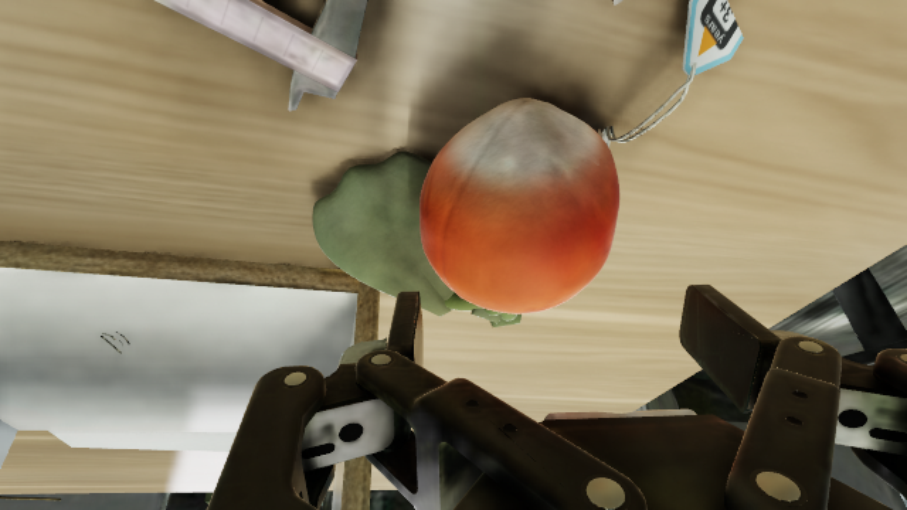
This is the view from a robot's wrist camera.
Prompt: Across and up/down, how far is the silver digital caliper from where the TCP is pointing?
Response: 3.0 inches left, then 2.9 inches up

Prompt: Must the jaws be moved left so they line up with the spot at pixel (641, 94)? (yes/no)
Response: no

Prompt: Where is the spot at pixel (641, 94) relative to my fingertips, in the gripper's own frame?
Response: 1.7 inches right, then 2.6 inches up, then 1.8 inches forward

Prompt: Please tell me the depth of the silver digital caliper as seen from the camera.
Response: 6.7 inches

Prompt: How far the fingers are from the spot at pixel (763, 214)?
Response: 6.4 inches

